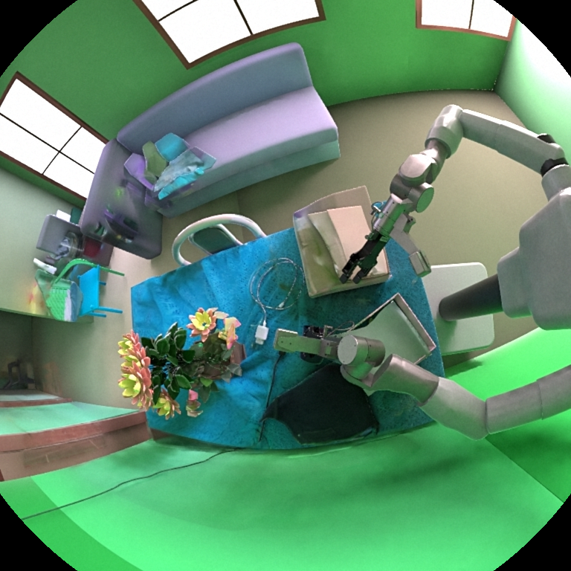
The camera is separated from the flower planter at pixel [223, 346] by 604 mm.
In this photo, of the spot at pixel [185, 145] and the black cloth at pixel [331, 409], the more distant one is the spot at pixel [185, 145].
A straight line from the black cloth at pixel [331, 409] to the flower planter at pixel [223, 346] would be 383 mm long.
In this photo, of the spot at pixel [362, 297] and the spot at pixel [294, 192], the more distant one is the spot at pixel [294, 192].
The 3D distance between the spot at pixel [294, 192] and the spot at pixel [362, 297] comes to 1246 mm.
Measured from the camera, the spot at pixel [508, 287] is 455 mm away.
